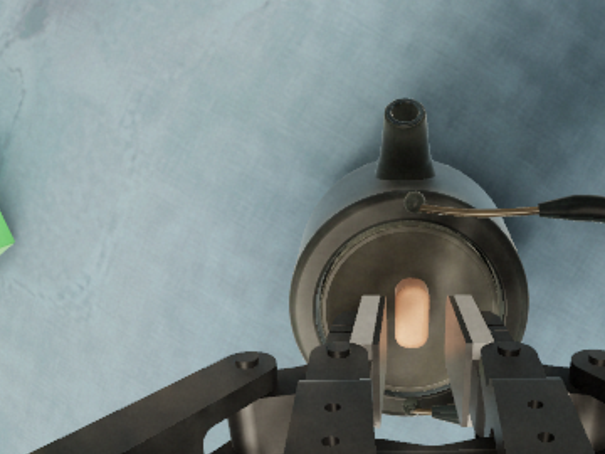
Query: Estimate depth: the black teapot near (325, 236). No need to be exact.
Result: 16 centimetres
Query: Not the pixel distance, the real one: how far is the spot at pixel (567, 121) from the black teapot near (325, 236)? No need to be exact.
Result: 12 centimetres
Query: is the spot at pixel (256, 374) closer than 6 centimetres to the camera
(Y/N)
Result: N
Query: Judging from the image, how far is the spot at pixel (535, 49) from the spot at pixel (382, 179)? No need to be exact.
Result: 10 centimetres
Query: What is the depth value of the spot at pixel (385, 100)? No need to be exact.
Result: 21 centimetres
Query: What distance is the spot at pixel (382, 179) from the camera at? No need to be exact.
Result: 17 centimetres
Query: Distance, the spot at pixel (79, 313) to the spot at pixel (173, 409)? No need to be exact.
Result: 20 centimetres
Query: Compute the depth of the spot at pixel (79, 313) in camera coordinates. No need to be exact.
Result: 26 centimetres
